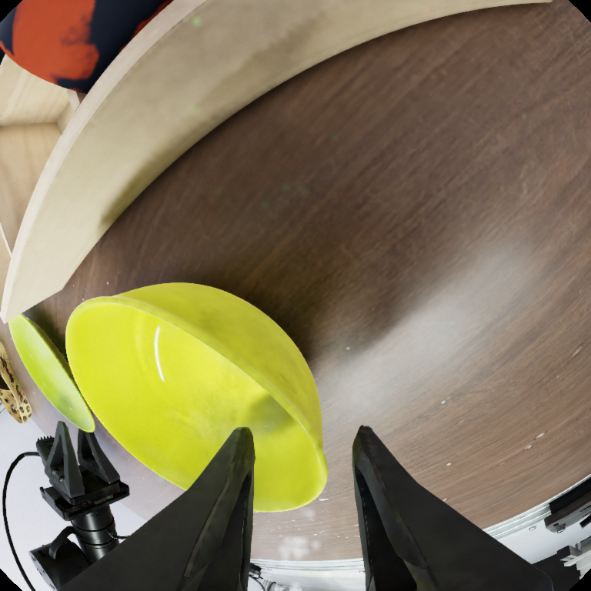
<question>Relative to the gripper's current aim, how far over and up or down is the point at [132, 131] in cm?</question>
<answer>left: 4.5, up: 9.9</answer>
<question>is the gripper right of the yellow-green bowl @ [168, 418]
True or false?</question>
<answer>true</answer>
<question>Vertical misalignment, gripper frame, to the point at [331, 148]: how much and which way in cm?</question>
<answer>up: 9.3</answer>
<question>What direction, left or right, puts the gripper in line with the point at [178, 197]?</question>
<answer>left</answer>
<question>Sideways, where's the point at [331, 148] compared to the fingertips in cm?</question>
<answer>right: 0.9</answer>
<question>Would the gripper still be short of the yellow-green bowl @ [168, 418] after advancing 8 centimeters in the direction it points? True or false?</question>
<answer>false</answer>
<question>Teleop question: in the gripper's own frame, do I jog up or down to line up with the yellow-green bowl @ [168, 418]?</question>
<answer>down</answer>
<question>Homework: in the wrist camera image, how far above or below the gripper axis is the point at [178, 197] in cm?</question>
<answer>up: 7.7</answer>
